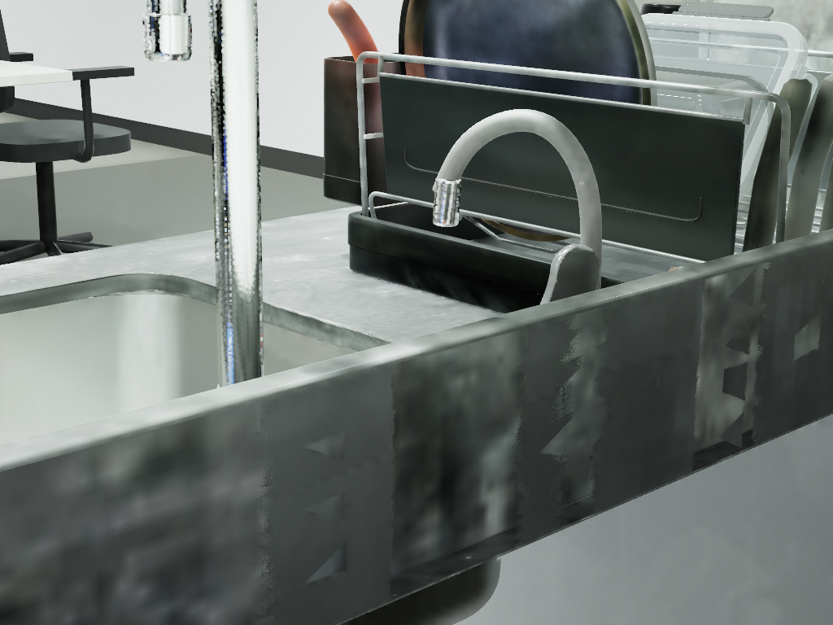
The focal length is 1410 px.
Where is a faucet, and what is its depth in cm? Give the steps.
Pixel: (238, 67)
Opposite edges: (213, 193), (260, 192)
Span in the image = √((260 − 213)² + (193 − 192)²) = 47 px
Real span ≈ 1.9 cm
Distance = focal length × real span / span in the image = 1410 × 1.9 / 47 = 57.0 cm
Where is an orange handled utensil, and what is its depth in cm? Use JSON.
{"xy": [342, 13], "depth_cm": 102.3}
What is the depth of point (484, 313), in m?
0.972
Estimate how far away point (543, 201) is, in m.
0.932
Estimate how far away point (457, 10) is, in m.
1.004
